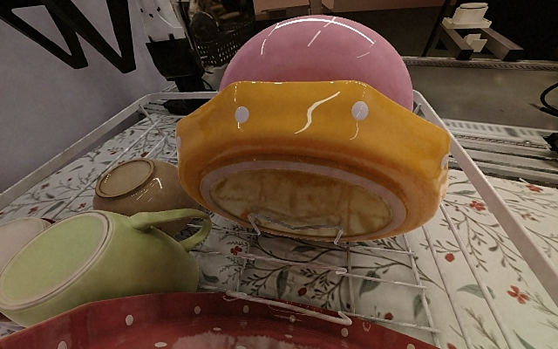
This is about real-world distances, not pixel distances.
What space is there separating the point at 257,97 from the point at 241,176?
0.047 metres

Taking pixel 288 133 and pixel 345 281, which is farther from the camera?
pixel 345 281

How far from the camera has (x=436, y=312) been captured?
172mm

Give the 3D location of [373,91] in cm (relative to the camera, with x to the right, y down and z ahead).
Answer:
(3.7, -3.2, 7.0)

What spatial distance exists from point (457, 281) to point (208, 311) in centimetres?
24.6

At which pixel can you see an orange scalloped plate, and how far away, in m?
[376, 181], 0.085 m

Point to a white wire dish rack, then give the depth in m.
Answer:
[492, 201], 0.122 m

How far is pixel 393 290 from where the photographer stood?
0.186 meters

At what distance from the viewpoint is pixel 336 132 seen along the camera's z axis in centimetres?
6.8

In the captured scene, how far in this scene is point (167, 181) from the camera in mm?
209

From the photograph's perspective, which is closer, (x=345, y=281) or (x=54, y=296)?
(x=54, y=296)

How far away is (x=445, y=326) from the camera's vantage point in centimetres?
16.5

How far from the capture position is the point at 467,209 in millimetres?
238

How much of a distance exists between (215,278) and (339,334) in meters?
0.138

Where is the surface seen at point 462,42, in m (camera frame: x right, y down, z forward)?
(0.599, -0.431, 0.589)

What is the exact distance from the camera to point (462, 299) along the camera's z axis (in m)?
0.177

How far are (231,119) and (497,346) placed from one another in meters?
0.278

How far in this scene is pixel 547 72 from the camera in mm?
469
